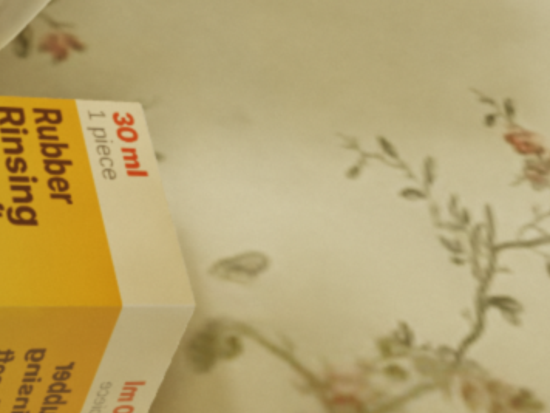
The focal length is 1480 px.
In the real scene, the point at (451,268) and the point at (138,211) are separated by 9.9 cm, point to point.
The point at (88,280) has a depth from the camera of 24.2 cm.
From the camera's viewpoint, the closer of the point at (138,211) and the point at (70,76) is the point at (138,211).
The distance between the lens and the point at (439,339) is 31.6 cm.
